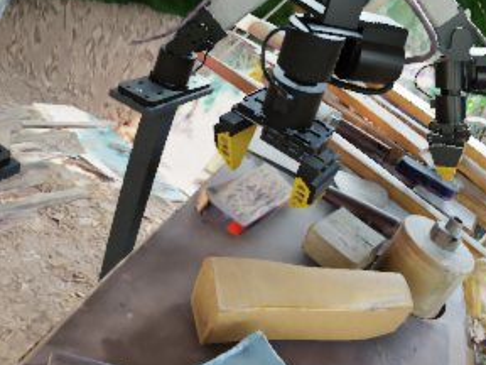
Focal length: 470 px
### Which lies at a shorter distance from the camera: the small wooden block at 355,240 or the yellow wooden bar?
Closer: the yellow wooden bar

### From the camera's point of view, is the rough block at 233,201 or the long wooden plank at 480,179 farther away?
That's the long wooden plank.

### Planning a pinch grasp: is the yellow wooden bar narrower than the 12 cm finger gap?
Yes.

